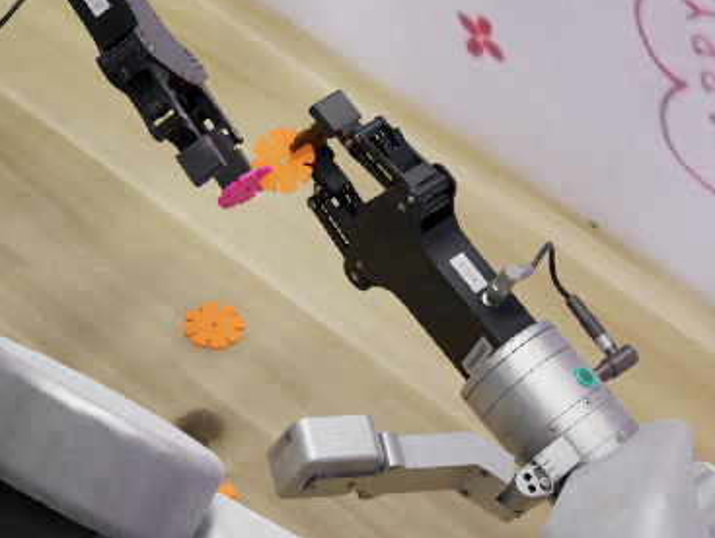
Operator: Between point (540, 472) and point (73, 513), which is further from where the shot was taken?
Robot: point (540, 472)
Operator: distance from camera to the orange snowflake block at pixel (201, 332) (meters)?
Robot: 2.35
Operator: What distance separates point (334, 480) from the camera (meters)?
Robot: 2.03
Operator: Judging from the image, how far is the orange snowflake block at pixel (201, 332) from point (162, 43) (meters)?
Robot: 0.24
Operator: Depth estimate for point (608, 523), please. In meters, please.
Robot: 1.96
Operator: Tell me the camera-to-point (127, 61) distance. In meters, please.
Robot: 2.13
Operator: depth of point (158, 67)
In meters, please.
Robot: 2.17
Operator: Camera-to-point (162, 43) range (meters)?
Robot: 2.16
